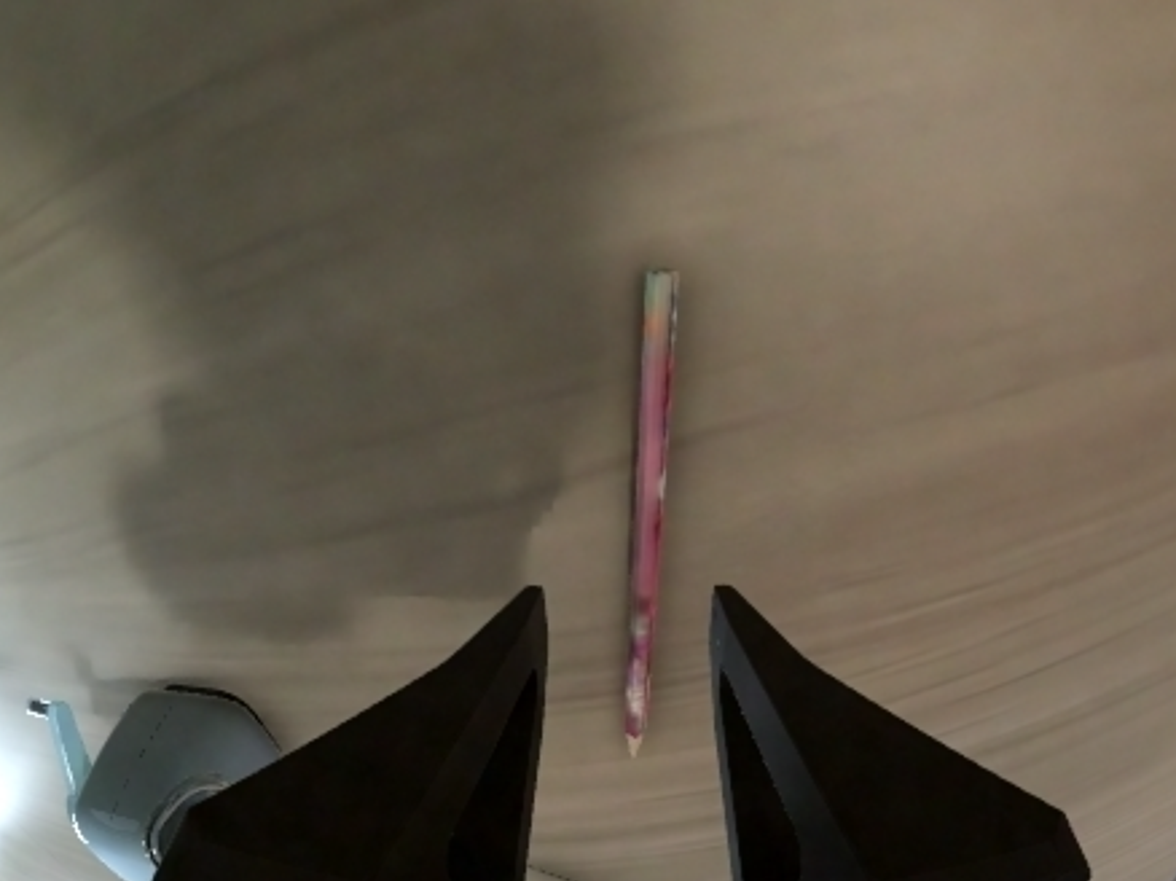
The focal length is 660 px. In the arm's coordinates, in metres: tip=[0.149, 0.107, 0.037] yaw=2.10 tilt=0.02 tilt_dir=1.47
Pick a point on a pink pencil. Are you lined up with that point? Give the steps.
Pink pencil: pixel (659, 377)
Going straight down, the gripper lands at: (627, 435)
Gap right in the image ≈ 0.007 m
Gap up in the image ≈ 0.020 m
Image right, in the arm's axes = (cos(yaw), sin(yaw)) = (cos(2.10), sin(2.10)) = (-0.505, 0.863)
Image up, in the arm's axes = (-sin(yaw), cos(yaw)) = (-0.863, -0.505)
Move = gap right · image right + gap up · image up = 0.007 · (-0.505, 0.863) + 0.020 · (-0.863, -0.505) = (-0.021, -0.004) m
Goal = tip + move = (0.149, 0.107) + (-0.021, -0.004) = (0.128, 0.103) m
Length of the move = √((-0.021)² + (-0.004)²) = 0.021 m
Lined up (within 0.02 m)? 0.021 ≥ 0.02, so no
